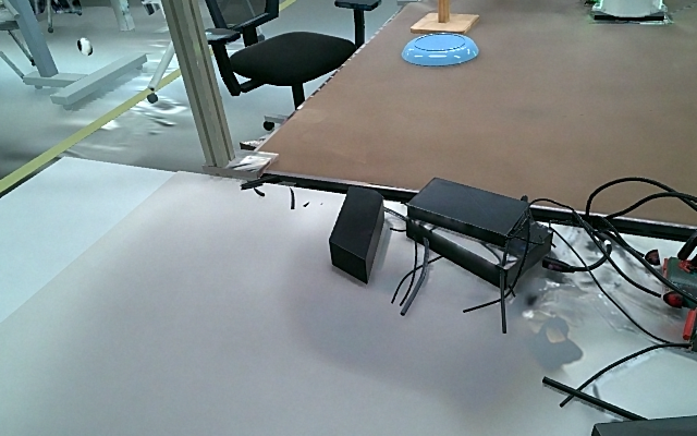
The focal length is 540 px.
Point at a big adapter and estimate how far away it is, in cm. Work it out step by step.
Location: (363, 238)
Edges: (333, 226), (379, 239)
Size in pixels = sqrt((379 - 333)^2 + (239 - 226)^2) = 48 px
Actual size: about 7.2 cm
Depth = focal length * actual size / size in pixels = 540 * 7.2 / 48 = 81.0 cm
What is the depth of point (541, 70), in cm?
126.1
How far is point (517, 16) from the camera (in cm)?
160.2
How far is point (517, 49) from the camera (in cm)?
138.4
